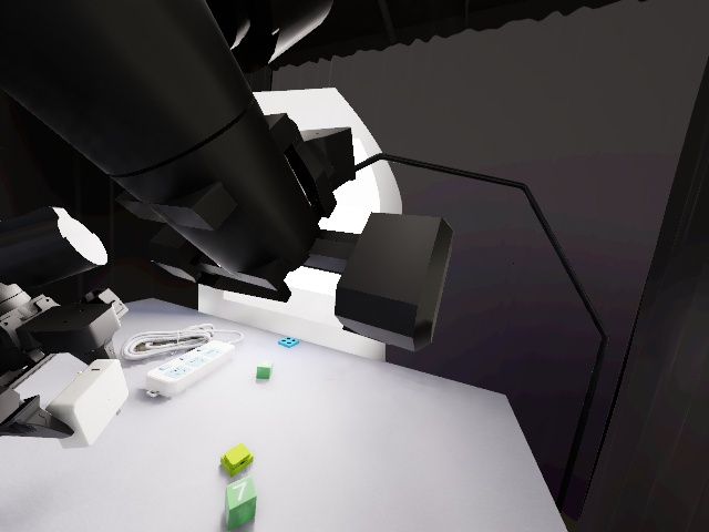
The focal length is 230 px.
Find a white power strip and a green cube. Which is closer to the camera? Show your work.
White power strip: pixel (165, 376), depth: about 44.9 cm
Green cube: pixel (243, 499), depth: about 26.9 cm
Depths: 26.9 < 44.9
Answer: green cube
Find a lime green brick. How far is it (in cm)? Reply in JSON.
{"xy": [240, 452], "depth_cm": 33.7}
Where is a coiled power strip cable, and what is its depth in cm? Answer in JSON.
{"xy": [164, 343], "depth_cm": 58.3}
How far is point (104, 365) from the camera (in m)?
0.303
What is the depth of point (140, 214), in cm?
9.3
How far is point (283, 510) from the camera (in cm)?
28.7
